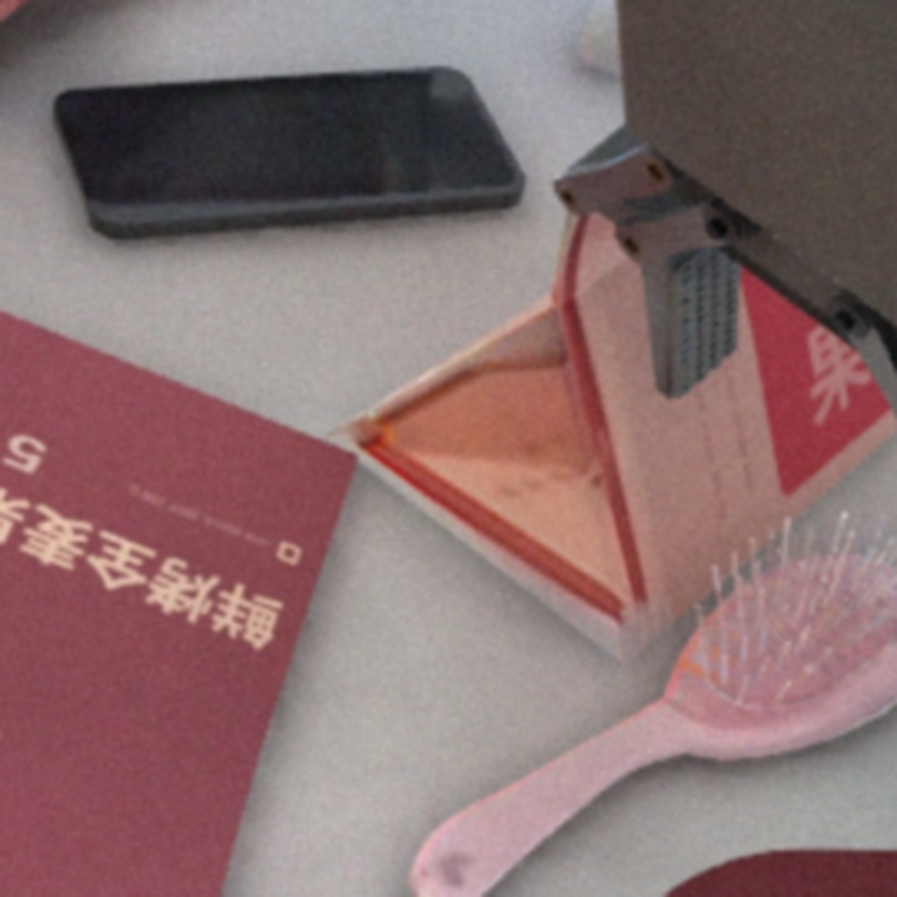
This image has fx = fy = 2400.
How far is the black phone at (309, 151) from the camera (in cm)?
81.1
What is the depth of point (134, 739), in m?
0.58
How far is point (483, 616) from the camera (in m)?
0.65
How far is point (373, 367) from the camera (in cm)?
72.3
